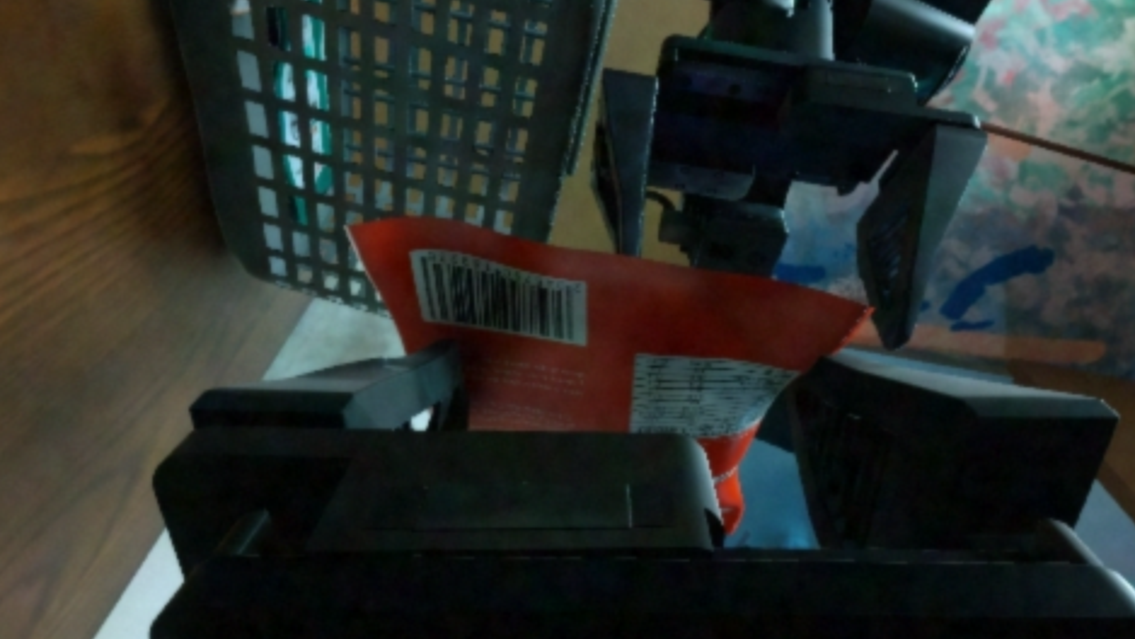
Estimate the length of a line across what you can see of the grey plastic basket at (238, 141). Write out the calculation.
Actual size ~ 28.0 cm
Opposite edges: (179, 47), (594, 88)
Size in the image = sqrt((594 - 179)**2 + (88 - 47)**2) = 417 px
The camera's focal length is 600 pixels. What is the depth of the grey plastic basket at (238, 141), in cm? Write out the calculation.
Depth = focal length * actual size / size in the image = 600 * 28.0 / 417 = 40.3 cm
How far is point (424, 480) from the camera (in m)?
0.07
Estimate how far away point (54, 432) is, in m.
0.36
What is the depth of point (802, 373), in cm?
14.5
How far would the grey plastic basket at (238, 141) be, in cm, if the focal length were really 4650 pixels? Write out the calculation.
Depth = focal length * actual size / size in the image = 4650 * 28.0 / 417 = 312.2 cm
